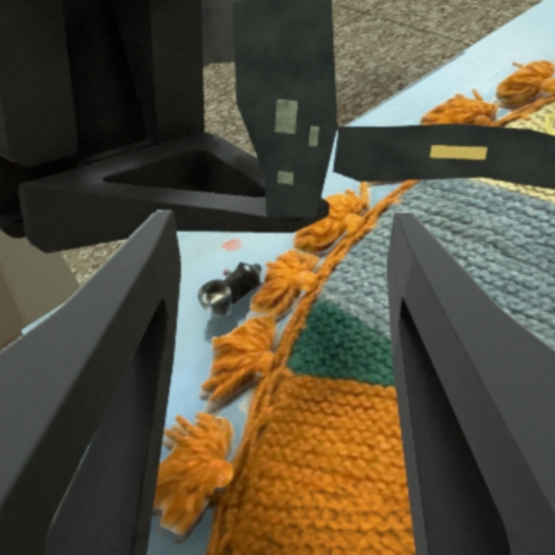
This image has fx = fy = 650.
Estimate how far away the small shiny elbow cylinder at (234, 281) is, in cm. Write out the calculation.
Actual size: about 3.4 cm
Opposite edges: (203, 310), (255, 263)
Apparent size = sqrt((255 - 203)^2 + (310 - 263)^2) = 70 px
Depth = focal length * actual size / apparent size = 650 * 3.4 / 70 = 31.6 cm
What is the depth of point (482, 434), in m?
0.065
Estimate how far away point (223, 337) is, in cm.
28.4
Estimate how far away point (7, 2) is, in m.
0.157
